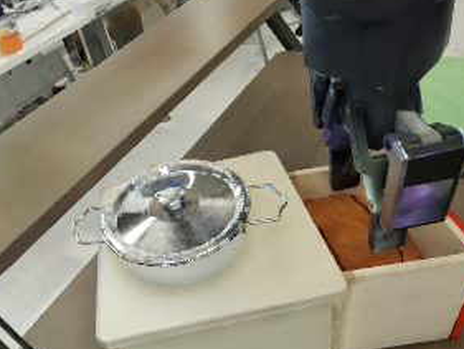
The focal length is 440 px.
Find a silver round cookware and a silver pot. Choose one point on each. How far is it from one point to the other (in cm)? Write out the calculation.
Silver round cookware: at (142, 207), depth ≈ 29.6 cm
Silver pot: at (215, 267), depth ≈ 26.8 cm
Offset across the image ≈ 5.7 cm
Depth offset = 29.6 - 26.8 = 2.8 cm
Straight-line distance = √(offset across the image² + depth offset²) = √(5.7² + 2.8²) = 6.4 cm
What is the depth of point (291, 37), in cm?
76.7
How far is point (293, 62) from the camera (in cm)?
73.0
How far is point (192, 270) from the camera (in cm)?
26.2
